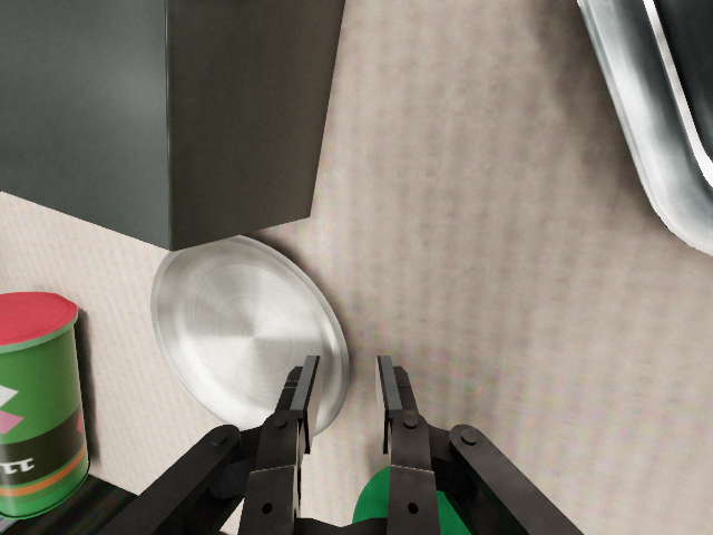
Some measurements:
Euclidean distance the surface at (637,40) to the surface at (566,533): 13.5 cm
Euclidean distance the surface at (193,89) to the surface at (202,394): 20.3 cm
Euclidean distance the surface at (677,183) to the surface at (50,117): 18.3 cm
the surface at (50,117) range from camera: 7.5 cm
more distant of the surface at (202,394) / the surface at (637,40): the surface at (202,394)
